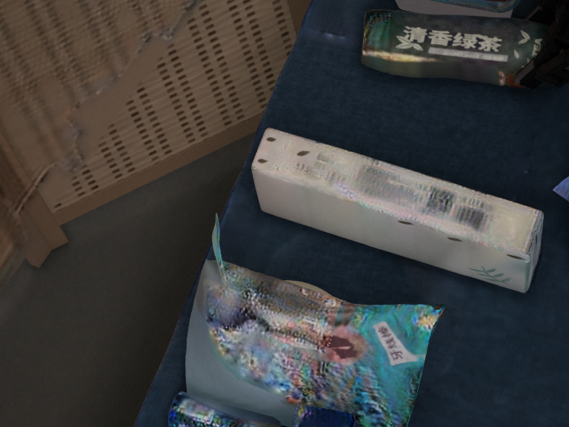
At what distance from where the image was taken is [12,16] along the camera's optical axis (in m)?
2.098

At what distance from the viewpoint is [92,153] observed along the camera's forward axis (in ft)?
7.809

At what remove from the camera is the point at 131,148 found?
2.412m

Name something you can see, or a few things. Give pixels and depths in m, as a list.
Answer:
- white long box (298,196): 1.538 m
- green drink bottle (407,35): 1.606 m

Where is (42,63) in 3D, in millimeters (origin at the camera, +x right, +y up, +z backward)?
(-314, 195, -2188)

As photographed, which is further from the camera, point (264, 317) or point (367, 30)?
point (367, 30)

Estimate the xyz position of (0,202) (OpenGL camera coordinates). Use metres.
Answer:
(-0.394, 0.015, -2.342)

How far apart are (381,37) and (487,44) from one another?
3.99 inches

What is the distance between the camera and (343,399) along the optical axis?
1413mm

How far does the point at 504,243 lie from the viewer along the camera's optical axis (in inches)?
57.64

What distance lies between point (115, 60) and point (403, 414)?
97.8 cm

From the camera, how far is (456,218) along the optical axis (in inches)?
58.39

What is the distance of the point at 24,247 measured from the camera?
244.4cm

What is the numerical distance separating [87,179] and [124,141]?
0.082 meters

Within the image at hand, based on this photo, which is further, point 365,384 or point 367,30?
point 367,30

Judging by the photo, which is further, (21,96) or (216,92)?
(216,92)

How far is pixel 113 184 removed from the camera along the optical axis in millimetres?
2457

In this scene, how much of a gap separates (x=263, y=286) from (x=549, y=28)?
36.9 centimetres
